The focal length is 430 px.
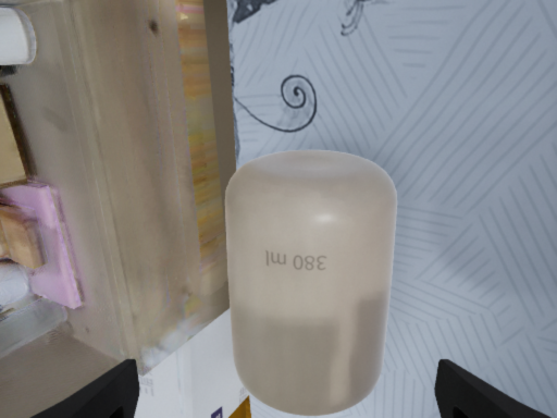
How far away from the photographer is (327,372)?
182mm

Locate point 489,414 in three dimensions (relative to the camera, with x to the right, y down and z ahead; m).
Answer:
(0.053, 0.052, 0.110)

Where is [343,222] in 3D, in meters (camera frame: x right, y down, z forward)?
(0.024, 0.005, 0.160)

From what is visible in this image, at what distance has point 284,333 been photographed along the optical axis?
177mm

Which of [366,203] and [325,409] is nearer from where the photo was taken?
[366,203]

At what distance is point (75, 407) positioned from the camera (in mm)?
106

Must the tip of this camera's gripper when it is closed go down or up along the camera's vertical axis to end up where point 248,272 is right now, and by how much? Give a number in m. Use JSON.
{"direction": "up", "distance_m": 0.029}

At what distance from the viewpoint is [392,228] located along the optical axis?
7.03 inches

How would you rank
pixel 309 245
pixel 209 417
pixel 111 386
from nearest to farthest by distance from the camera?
pixel 111 386 < pixel 309 245 < pixel 209 417

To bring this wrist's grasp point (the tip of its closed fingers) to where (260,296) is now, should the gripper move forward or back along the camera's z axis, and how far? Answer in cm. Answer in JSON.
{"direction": "forward", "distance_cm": 3.1}

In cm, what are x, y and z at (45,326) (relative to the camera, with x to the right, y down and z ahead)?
(-32.6, 16.3, 60.7)

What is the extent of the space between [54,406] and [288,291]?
8.8cm

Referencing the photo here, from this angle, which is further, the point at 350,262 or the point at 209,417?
the point at 209,417

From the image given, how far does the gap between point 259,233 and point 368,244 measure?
0.042 meters

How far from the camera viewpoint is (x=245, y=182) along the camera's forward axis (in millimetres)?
175

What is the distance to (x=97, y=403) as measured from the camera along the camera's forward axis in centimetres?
11.4

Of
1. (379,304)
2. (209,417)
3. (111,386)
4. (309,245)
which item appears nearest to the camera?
(111,386)

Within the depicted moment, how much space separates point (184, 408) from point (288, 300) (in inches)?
25.10

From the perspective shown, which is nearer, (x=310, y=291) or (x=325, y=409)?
(x=310, y=291)

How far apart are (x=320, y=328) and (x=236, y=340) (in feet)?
0.155

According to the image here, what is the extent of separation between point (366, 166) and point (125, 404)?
0.410 ft

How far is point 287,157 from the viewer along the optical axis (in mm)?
198

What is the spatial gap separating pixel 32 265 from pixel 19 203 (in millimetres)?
85

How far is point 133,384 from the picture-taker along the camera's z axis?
0.140 m

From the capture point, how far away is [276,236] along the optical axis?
0.535 feet

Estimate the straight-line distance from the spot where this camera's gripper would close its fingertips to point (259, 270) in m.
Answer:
0.043

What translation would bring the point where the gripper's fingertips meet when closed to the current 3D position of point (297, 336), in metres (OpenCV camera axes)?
(0.005, -0.004, 0.031)
